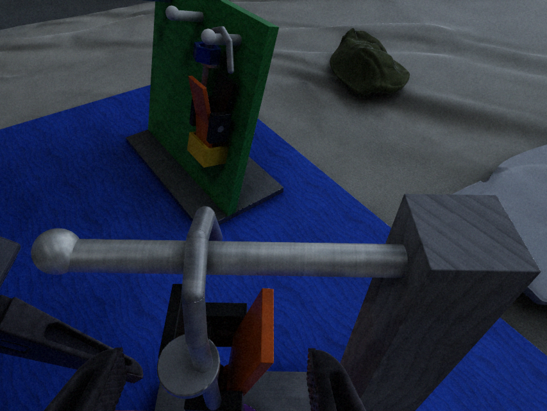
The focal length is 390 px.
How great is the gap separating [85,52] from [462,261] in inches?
28.36

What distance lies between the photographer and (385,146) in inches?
20.25

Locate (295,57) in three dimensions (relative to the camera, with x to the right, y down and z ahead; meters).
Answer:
(0.036, -0.246, 0.653)

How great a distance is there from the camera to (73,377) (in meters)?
0.089

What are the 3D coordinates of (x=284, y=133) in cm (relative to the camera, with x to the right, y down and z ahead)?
(1.4, -9.7, 53.0)

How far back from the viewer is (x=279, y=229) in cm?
38.2

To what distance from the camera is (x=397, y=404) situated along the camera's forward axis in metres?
0.135

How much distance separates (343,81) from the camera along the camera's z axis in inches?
22.89

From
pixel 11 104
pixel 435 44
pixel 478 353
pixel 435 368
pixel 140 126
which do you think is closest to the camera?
pixel 435 368

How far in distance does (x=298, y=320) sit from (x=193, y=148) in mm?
175

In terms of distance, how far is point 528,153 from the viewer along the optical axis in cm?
47.4

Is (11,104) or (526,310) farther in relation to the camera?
(11,104)

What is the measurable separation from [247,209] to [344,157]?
0.565ft

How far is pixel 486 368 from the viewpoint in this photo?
0.966ft

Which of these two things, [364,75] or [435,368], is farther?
[364,75]

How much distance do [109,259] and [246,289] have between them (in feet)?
0.827

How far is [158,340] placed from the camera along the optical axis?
29.8 centimetres
